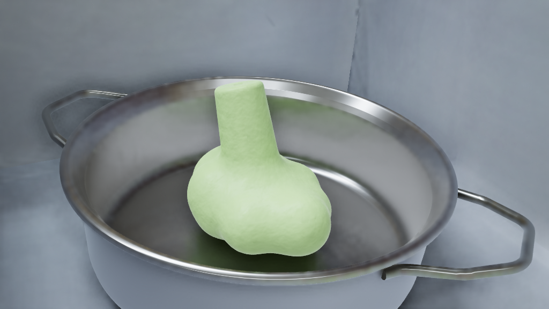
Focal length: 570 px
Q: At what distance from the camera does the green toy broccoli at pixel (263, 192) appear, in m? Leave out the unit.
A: 0.138
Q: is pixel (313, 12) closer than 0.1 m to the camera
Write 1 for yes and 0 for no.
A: 0
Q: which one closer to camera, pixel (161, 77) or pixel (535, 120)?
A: pixel (535, 120)
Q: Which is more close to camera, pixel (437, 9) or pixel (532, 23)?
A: pixel (532, 23)
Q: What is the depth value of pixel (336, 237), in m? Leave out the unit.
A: 0.156
